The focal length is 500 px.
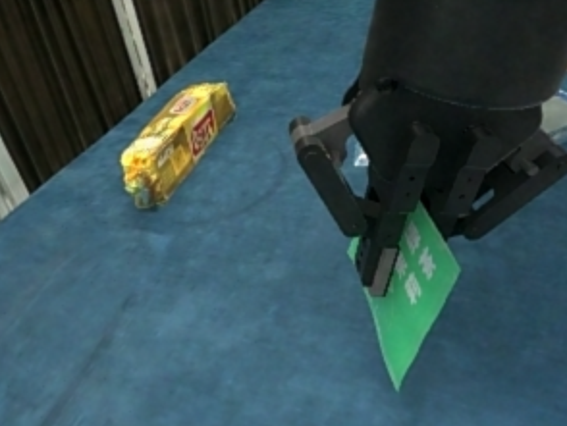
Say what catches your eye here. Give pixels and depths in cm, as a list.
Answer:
- green sachet (405, 324): 25.7 cm
- yellow biscuit pack (178, 135): 49.4 cm

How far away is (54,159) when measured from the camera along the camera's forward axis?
69.5 centimetres

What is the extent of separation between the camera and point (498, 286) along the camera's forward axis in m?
0.370

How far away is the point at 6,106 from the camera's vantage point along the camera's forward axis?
587 mm

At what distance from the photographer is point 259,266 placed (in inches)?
16.08

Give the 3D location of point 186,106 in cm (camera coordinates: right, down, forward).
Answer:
(-11.0, -12.1, 53.2)

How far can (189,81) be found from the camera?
2.283ft

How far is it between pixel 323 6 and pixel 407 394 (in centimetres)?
73.1

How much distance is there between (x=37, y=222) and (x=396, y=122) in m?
0.411

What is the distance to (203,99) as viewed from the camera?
54.1 centimetres

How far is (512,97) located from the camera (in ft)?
0.573

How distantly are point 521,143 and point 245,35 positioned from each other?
2.188 feet

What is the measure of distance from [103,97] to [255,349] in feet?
2.083

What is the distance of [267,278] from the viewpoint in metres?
0.399

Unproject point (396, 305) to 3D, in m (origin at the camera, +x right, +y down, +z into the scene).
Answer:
(0.054, 0.042, 0.266)
